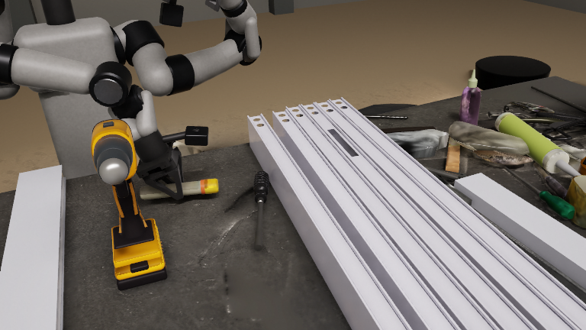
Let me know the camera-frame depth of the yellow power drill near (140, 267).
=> 0.769 m
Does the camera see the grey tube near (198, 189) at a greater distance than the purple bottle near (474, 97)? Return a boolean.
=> false
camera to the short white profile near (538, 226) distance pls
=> 0.829 m
